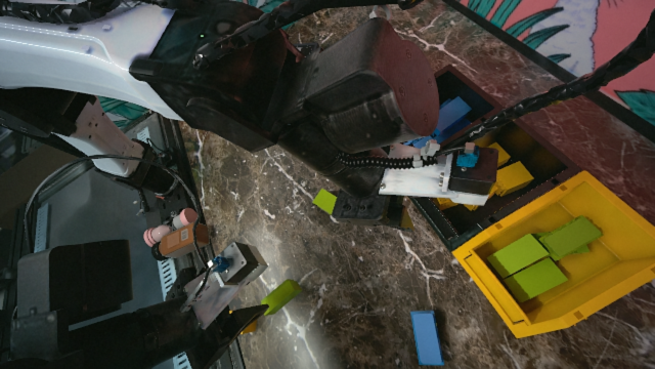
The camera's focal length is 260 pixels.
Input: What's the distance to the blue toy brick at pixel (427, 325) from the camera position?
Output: The distance between the lens and the blue toy brick at pixel (427, 325) is 35.6 centimeters.
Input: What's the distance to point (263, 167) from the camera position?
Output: The distance between the lens and point (263, 167) is 57.2 centimeters.
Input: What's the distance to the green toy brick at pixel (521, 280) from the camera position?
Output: The distance between the lens and the green toy brick at pixel (521, 280) is 34.7 centimeters.
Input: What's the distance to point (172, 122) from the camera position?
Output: The distance between the lens and point (172, 122) is 73.3 centimeters.
